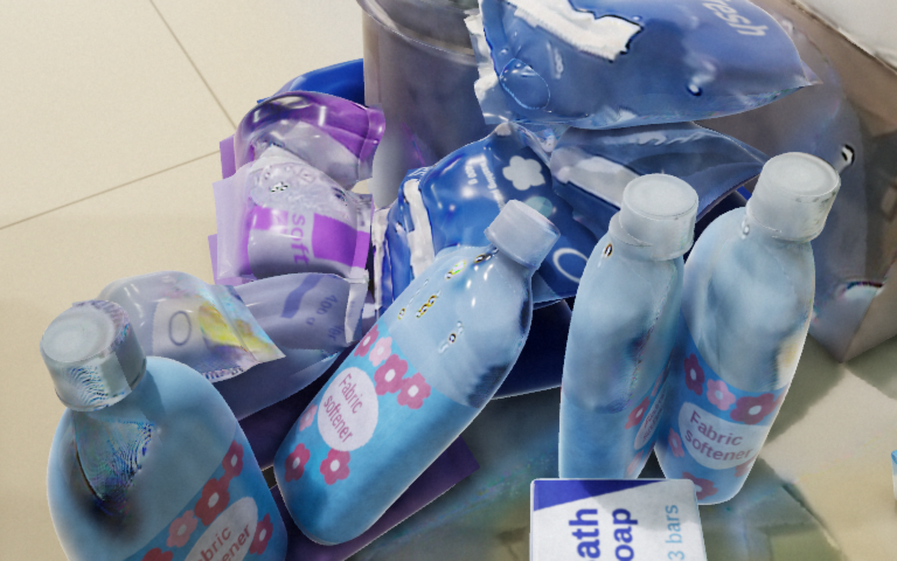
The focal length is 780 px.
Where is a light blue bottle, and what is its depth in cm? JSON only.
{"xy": [479, 341], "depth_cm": 35.9}
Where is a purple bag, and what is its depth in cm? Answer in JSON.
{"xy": [335, 150], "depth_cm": 49.1}
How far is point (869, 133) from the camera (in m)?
0.42
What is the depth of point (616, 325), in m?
0.32
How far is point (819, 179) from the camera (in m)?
0.30
